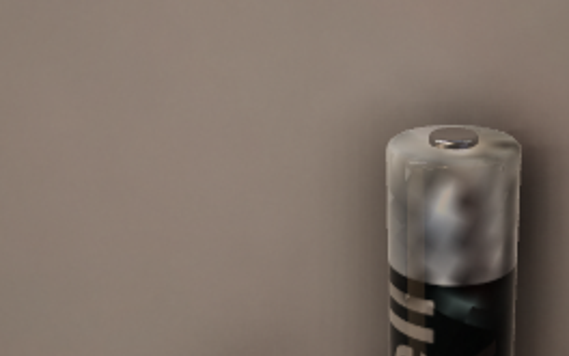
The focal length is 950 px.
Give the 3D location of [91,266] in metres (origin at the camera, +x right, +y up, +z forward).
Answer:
(-0.023, -0.011, 0.117)

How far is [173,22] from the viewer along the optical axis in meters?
0.105

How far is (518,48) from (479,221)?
2.0 cm

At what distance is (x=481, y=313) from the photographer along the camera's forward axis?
0.097 m

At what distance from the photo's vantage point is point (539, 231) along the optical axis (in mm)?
107

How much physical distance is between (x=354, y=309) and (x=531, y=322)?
21 millimetres

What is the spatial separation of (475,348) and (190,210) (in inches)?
1.45

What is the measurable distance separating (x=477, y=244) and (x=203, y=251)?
0.035 m

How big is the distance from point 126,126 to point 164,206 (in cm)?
1.0

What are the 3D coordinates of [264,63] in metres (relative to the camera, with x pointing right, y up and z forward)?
(-0.002, 0.013, 0.105)

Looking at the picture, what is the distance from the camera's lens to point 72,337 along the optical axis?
12.0 cm

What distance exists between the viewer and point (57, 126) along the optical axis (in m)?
0.111

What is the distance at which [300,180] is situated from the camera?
4.29 inches

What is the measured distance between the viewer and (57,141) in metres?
0.112

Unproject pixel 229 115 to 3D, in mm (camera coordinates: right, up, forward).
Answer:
(-6, 7, 108)

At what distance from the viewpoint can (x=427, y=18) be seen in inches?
3.96

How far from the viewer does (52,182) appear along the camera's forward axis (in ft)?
0.372
